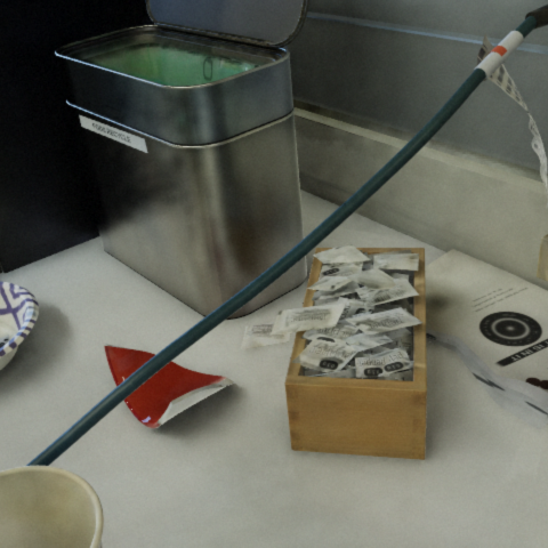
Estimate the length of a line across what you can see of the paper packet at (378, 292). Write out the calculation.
Actual size: about 4.0 cm
Endpoints: (360, 297), (411, 285)
Apparent size = sqrt((411 - 360)^2 + (297 - 285)^2) = 52 px
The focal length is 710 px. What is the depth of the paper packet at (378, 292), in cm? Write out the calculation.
Depth = focal length * actual size / apparent size = 710 * 4.0 / 52 = 54.6 cm
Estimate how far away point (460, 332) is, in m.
0.575
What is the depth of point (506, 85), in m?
0.475
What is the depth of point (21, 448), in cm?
53.1
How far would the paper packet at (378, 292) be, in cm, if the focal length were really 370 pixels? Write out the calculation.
Depth = focal length * actual size / apparent size = 370 * 4.0 / 52 = 28.5 cm
